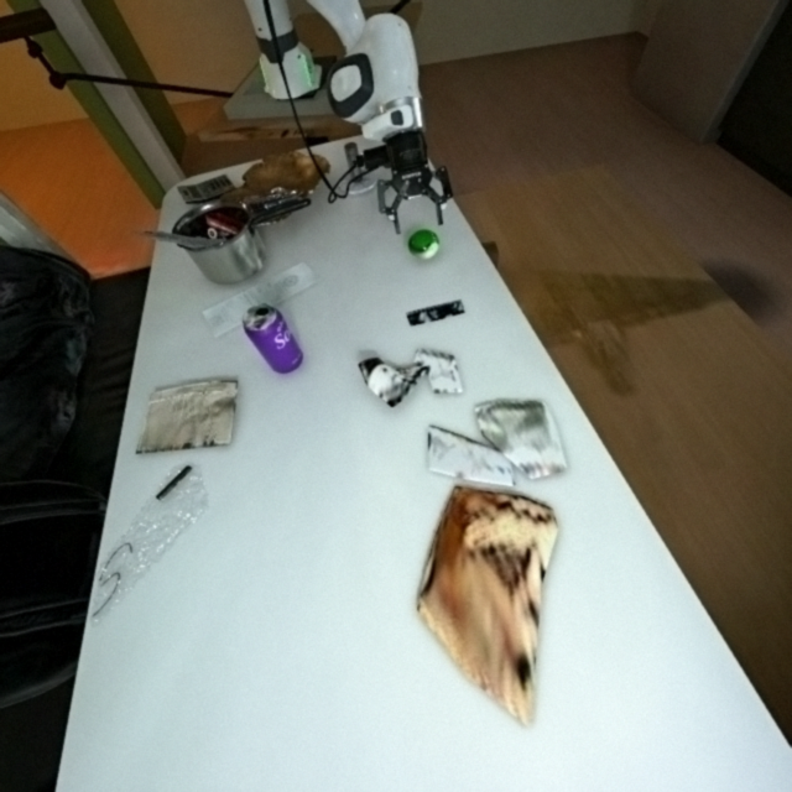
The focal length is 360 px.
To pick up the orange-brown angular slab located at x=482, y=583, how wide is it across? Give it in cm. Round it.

approx. 14 cm

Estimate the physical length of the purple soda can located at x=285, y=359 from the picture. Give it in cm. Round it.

approx. 13 cm

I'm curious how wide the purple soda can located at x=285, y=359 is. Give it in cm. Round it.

approx. 6 cm

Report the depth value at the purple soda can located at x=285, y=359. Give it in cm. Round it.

approx. 63 cm

